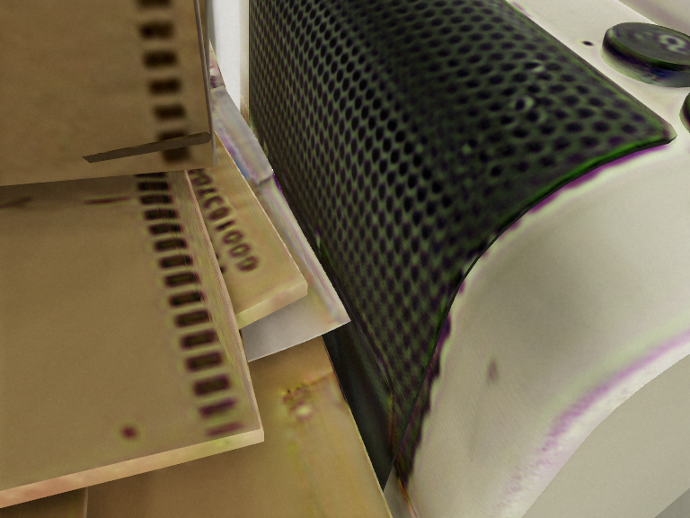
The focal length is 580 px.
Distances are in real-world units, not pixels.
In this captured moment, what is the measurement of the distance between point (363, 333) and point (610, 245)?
0.404 ft

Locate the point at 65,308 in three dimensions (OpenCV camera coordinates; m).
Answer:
(-0.073, 0.013, 0.151)

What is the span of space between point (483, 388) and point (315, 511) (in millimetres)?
60

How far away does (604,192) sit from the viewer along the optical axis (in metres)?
0.141

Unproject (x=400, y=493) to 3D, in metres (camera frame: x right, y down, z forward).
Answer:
(0.022, 0.094, 0.232)

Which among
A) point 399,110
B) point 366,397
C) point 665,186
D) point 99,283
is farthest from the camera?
point 366,397

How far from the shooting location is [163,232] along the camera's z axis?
175 mm

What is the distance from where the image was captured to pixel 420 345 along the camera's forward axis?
0.187 meters

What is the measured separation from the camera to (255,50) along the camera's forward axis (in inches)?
13.19

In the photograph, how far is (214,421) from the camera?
134 mm

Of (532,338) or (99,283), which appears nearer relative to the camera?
(532,338)

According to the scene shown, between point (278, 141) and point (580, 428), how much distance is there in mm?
233

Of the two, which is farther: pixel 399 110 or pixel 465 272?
pixel 399 110

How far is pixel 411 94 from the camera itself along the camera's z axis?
0.190 m

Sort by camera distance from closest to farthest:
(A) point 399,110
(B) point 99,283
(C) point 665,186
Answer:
(C) point 665,186, (B) point 99,283, (A) point 399,110

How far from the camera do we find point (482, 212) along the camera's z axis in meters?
0.156

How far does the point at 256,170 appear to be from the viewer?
253 mm

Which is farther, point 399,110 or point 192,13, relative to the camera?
point 399,110

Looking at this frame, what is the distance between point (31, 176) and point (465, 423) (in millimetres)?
140

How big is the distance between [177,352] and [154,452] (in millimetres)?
27

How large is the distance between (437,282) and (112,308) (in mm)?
91

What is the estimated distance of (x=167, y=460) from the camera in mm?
128

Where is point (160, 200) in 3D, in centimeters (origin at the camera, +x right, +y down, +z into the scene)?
(-5.9, -1.9, 18.5)
